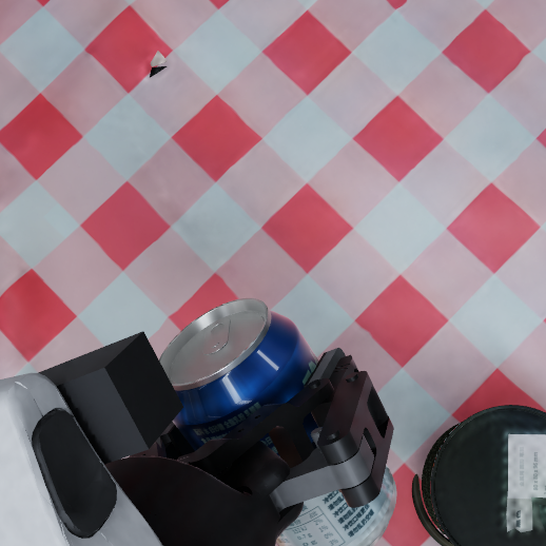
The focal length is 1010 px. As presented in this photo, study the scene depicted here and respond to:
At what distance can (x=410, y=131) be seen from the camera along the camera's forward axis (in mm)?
635

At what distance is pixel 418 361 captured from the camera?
611 millimetres

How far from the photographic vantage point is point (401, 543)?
59.3cm

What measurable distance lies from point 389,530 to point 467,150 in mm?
238

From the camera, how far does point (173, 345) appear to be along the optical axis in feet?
1.41

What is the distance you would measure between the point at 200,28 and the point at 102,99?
0.08m

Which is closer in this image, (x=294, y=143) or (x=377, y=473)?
(x=377, y=473)

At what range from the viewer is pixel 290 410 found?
1.218 ft

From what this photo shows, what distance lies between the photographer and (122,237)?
24.86 inches

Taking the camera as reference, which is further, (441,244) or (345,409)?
(441,244)

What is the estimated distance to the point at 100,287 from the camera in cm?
62.7

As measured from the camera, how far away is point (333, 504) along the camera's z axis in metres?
0.42

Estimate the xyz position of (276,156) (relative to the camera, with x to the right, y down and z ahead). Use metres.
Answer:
(0.002, -0.073, 0.636)

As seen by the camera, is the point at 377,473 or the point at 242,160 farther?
the point at 242,160

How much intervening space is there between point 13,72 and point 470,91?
0.29 metres

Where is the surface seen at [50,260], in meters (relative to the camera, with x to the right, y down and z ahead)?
(-0.138, -0.007, 0.629)

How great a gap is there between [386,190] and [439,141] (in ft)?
0.15
